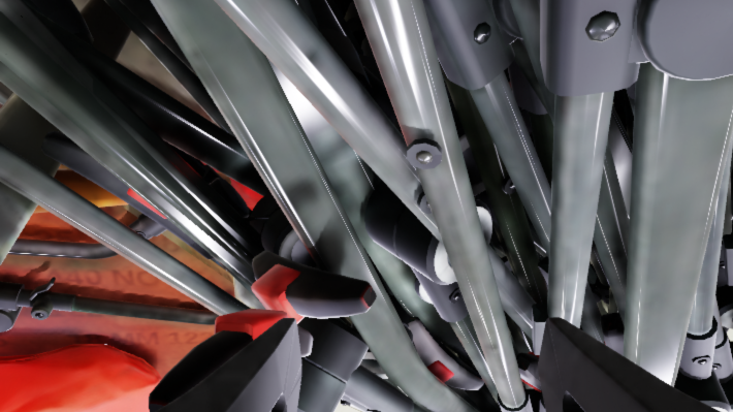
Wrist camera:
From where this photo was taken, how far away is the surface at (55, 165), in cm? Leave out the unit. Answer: 31.6
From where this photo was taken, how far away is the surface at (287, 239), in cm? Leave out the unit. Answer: 33.7
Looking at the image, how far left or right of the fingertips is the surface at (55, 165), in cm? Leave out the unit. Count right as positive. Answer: -22.4
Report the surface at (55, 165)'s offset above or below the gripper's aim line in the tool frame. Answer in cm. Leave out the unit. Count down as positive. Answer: 4.7
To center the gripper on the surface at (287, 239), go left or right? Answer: left
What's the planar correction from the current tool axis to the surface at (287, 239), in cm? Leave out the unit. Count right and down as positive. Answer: [-8.0, 10.0]
